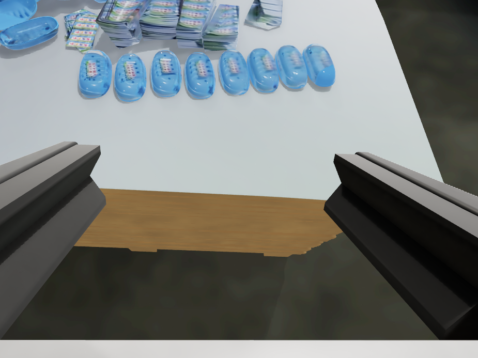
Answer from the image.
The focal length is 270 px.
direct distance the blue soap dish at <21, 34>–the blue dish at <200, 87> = 39.0 centimeters
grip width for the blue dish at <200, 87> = 5.9 centimeters
